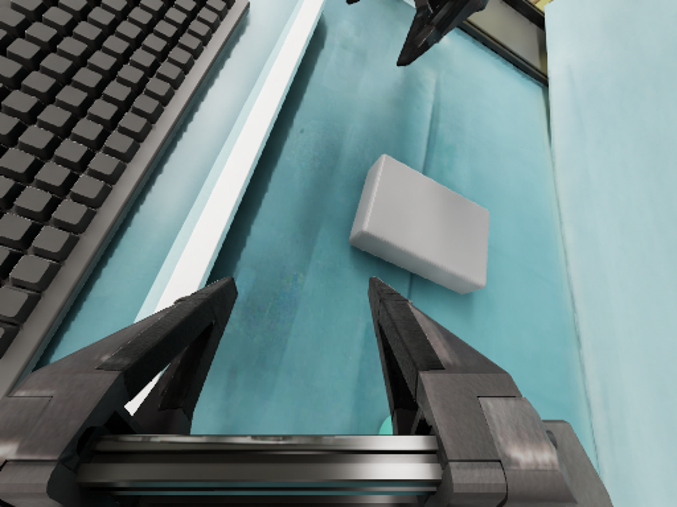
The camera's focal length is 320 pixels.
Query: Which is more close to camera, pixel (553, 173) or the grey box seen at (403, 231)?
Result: The grey box seen at (403, 231) is nearer.
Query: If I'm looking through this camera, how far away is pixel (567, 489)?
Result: 64 mm or so.
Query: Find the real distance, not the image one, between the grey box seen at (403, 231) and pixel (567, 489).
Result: Best guess: 215 mm.
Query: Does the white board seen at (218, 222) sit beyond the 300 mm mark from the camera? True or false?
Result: false
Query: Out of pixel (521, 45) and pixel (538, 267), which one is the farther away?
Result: The farther one is pixel (521, 45).
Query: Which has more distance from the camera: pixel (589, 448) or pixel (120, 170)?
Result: That's pixel (589, 448).
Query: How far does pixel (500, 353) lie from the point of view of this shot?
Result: Maybe 309 mm.
